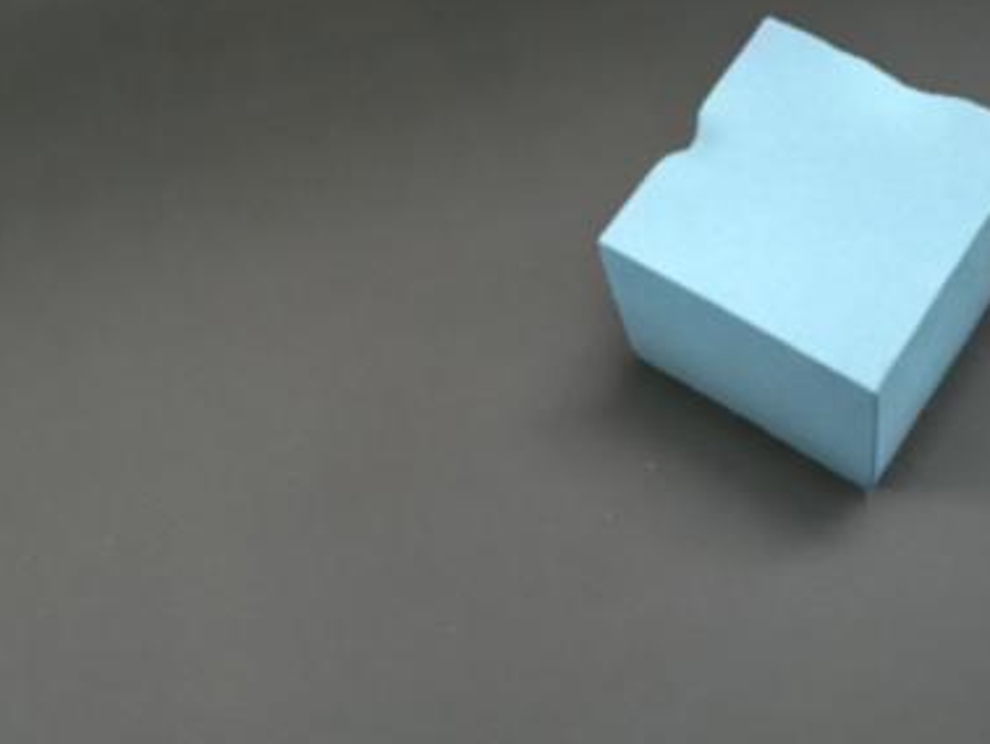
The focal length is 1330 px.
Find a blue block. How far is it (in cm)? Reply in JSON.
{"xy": [831, 320], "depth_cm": 23.7}
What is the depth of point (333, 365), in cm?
32.3
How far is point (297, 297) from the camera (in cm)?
33.5
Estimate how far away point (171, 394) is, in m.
0.33
